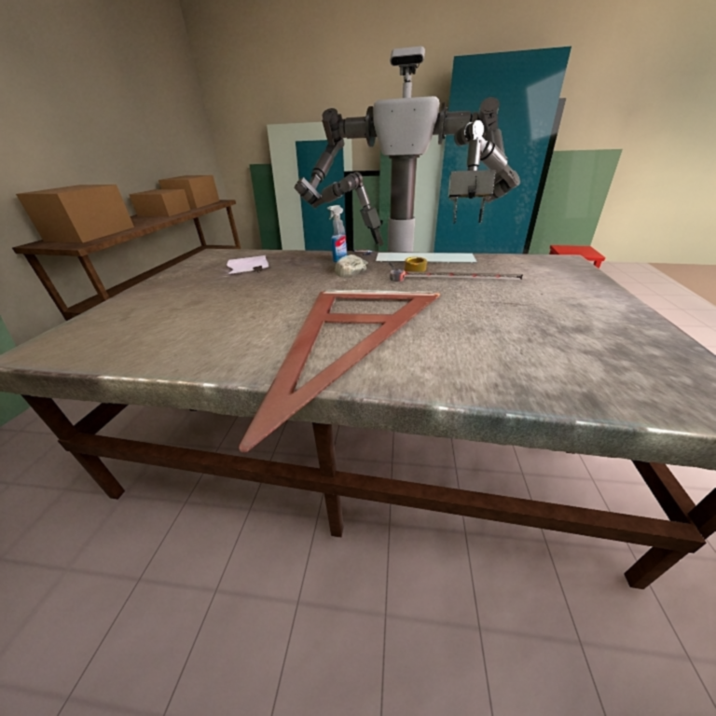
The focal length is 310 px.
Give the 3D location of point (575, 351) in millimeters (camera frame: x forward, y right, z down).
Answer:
(923, 638, -18)

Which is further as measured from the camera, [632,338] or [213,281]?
[213,281]

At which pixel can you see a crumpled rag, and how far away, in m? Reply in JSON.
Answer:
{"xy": [354, 265], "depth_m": 1.525}

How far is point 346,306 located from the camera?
122.4 centimetres

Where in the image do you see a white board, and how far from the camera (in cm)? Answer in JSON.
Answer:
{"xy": [444, 256], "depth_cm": 165.8}

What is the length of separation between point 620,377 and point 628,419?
0.561 ft

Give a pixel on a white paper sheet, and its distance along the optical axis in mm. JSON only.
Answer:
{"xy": [240, 268], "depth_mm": 1615}

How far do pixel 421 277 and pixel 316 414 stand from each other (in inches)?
35.22

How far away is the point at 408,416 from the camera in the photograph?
0.781 meters

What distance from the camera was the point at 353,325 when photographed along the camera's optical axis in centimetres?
109.5

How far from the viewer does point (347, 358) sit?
36.09 inches

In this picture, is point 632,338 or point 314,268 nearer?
point 632,338

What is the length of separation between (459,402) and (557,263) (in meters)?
1.200

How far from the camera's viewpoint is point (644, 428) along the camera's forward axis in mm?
682

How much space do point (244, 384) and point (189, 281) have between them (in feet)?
3.059

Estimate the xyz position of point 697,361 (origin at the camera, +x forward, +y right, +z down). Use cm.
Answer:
(86.8, 93.6, 0.9)

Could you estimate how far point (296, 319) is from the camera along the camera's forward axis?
1.149 metres

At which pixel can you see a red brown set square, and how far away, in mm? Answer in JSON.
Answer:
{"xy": [292, 368], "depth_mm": 886}

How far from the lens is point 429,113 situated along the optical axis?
1.512 meters

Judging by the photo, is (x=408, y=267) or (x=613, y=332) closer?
(x=613, y=332)

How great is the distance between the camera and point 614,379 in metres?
0.816
